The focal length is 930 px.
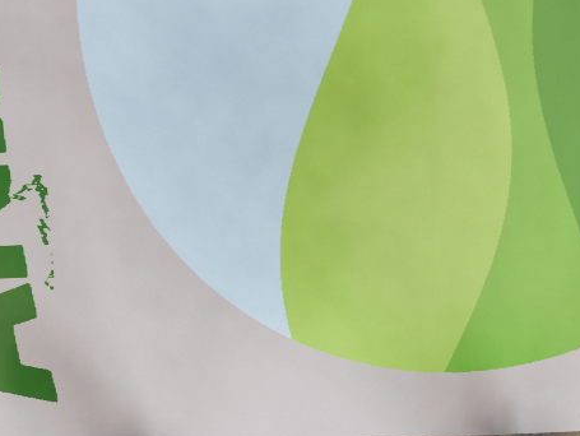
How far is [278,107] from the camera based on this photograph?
0.155 m

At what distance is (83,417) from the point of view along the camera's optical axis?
0.159 m

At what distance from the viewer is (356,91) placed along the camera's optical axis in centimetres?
15.6

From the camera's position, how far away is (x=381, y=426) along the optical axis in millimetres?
168

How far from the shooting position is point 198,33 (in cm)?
15.1

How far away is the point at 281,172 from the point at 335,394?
0.041m

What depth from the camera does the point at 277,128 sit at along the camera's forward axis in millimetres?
156

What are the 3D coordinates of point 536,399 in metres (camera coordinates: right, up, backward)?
(0.043, -0.033, -0.171)

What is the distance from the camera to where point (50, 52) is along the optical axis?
0.487 feet

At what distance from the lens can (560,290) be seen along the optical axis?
168 mm

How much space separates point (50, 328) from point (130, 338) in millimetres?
14

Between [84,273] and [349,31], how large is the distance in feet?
0.193

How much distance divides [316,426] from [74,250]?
53 mm

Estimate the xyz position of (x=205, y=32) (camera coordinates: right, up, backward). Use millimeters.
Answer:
(-14, 30, -151)

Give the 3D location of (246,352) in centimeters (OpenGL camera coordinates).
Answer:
(-0.8, -2.4, -16.2)

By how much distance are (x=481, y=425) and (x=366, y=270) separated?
0.036 metres

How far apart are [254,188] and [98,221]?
0.087ft

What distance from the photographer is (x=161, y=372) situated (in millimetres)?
160
